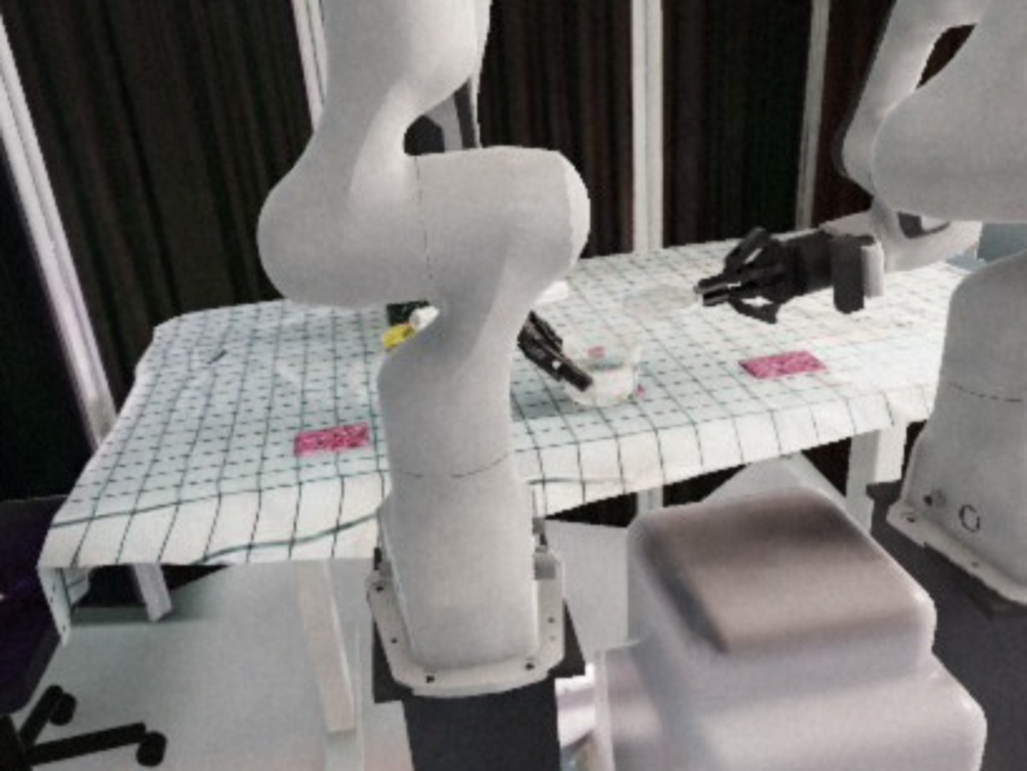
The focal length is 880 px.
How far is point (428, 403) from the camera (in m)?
0.694
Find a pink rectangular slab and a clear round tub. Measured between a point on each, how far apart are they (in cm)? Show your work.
Pink rectangular slab: at (335, 440), depth ≈ 110.9 cm
Clear round tub: at (611, 372), depth ≈ 109.8 cm
Difference across the image ≈ 35.5 cm
Depth difference = 110.9 - 109.8 = 1.1 cm
Straight-line distance = √(difference across the image² + depth difference²) = √(35.5² + 1.1²) = 35.5 cm
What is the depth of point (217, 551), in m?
1.021
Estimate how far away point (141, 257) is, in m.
1.773
